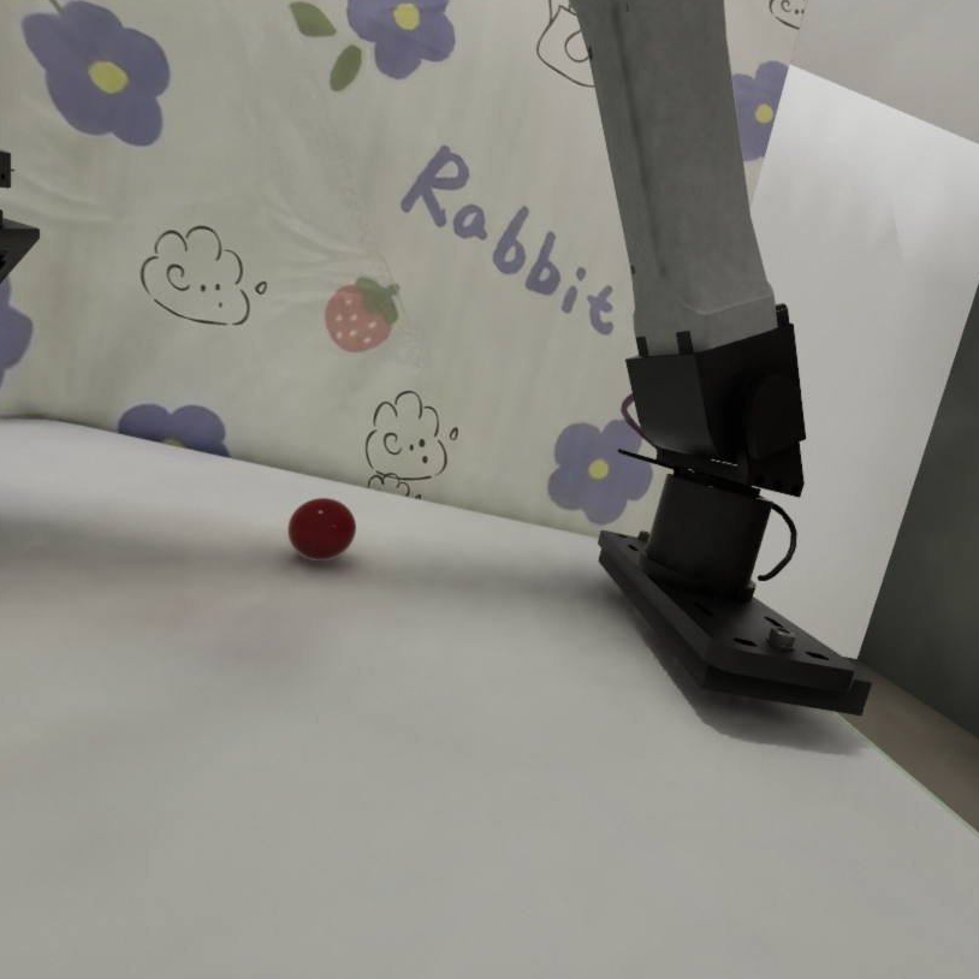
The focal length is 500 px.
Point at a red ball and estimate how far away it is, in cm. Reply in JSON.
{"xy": [322, 524], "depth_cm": 27.1}
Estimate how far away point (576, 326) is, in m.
0.556
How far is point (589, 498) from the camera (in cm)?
58.2
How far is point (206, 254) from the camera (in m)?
0.485
